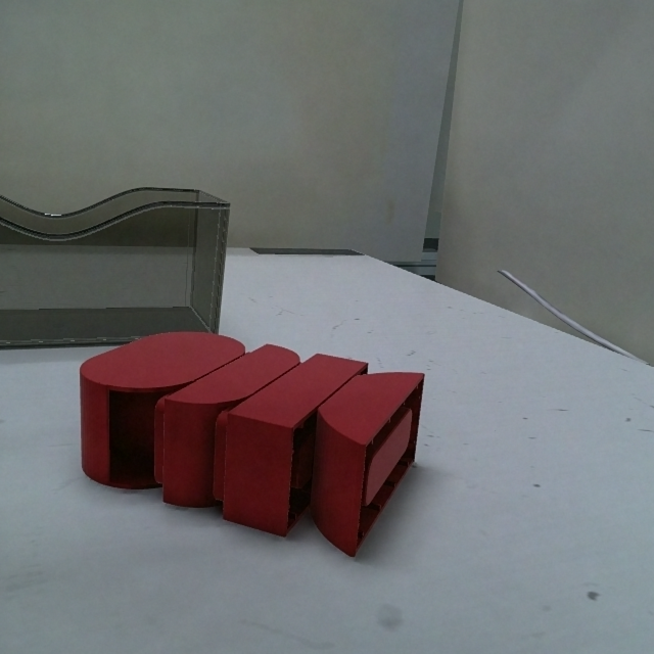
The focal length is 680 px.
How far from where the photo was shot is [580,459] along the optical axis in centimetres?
24.5

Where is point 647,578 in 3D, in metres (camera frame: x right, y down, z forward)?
(0.083, 0.066, 0.177)

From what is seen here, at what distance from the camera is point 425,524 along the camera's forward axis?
0.194 m

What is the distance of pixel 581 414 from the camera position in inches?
11.41

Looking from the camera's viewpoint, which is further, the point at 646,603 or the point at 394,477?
the point at 394,477

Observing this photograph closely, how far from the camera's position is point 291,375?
0.212 meters

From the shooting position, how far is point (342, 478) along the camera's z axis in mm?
173

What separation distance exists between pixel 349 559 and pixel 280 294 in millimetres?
311

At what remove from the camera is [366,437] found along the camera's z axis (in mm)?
170

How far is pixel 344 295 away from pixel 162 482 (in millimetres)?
303

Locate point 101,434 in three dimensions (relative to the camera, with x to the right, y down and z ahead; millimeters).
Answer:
(-65, 31, 197)

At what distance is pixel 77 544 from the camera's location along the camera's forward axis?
172mm

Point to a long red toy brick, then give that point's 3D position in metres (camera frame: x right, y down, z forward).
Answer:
(245, 456), at (-0.022, 0.034, 0.180)

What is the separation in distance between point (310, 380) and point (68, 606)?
9.0 cm

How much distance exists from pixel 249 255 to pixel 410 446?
0.417 meters

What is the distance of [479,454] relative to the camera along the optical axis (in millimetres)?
243

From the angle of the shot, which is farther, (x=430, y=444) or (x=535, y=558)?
(x=430, y=444)

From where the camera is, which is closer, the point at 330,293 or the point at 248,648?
the point at 248,648
